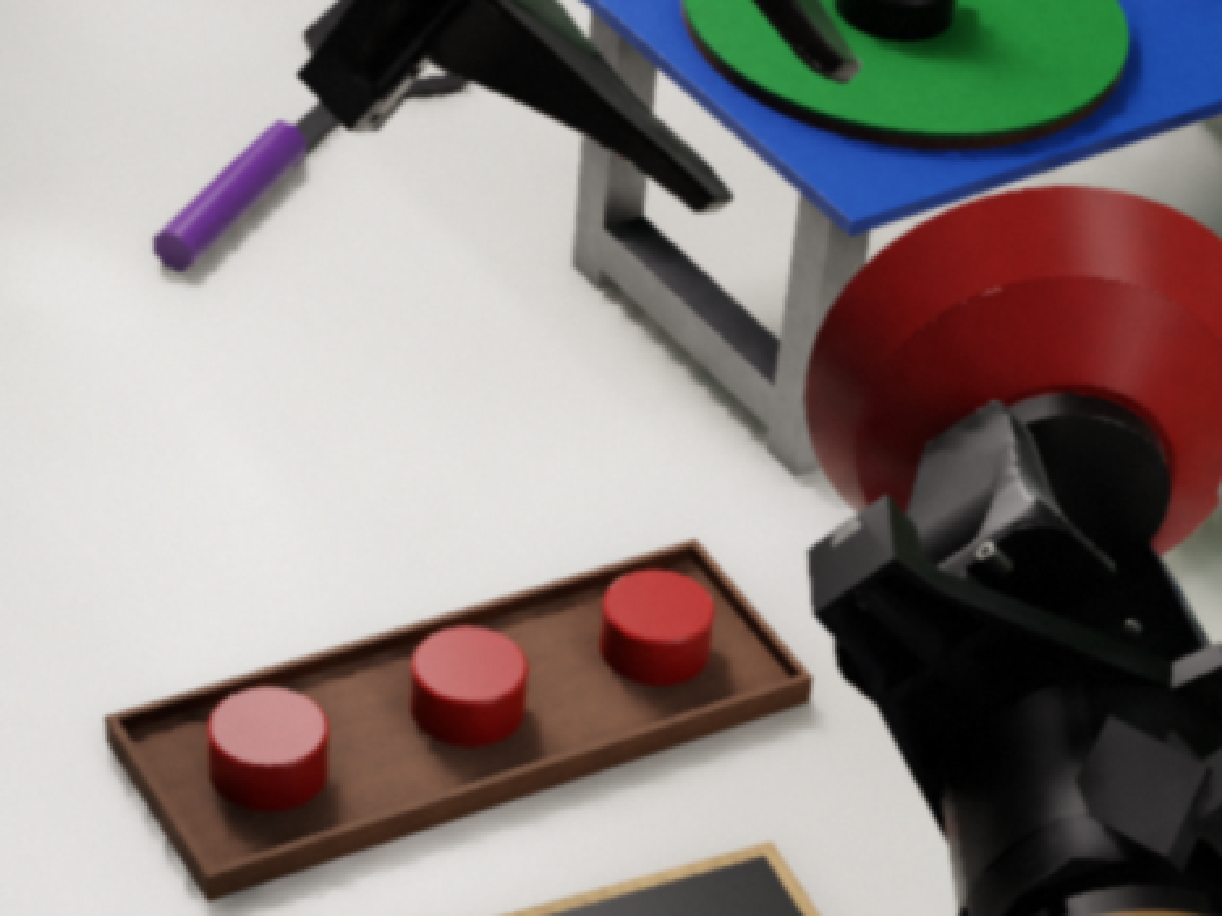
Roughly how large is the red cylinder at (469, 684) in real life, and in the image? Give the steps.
Real size ≈ 4.0 cm
Endpoints: (469, 625), (469, 748)
Size in pixels = 748 - 625 = 123 px
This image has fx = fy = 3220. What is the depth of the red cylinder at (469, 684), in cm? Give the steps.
Distance from the camera = focal length * real size / size in pixels = 3220 * 4.0 / 123 = 104.7 cm
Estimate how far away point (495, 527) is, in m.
1.088
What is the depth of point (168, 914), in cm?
94.6
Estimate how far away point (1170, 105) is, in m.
1.103
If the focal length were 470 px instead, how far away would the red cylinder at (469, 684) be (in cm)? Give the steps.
Distance from the camera = focal length * real size / size in pixels = 470 * 4.0 / 123 = 15.3 cm
